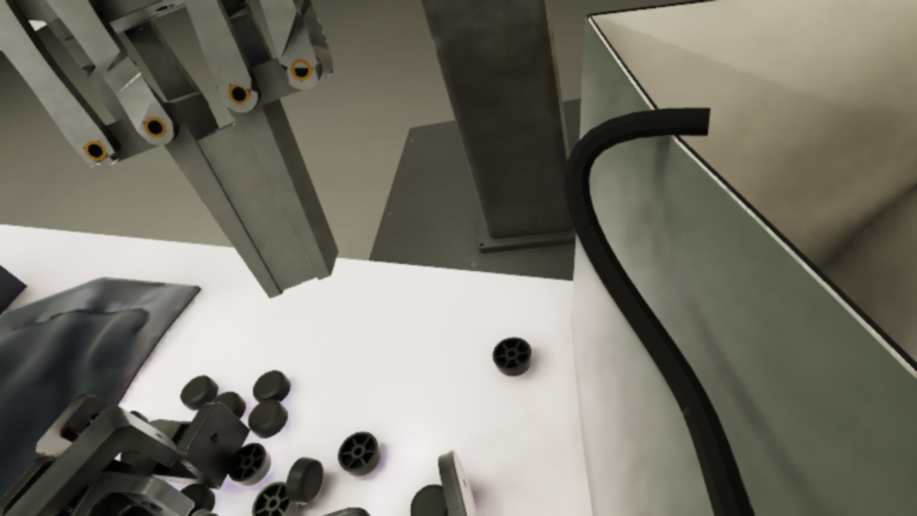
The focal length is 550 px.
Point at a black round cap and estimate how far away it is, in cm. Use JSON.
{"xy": [354, 454], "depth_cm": 29.6}
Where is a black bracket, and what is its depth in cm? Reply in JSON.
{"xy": [141, 436], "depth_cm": 29.5}
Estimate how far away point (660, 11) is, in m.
0.131
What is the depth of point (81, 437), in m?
0.302
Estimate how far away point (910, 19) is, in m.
0.139
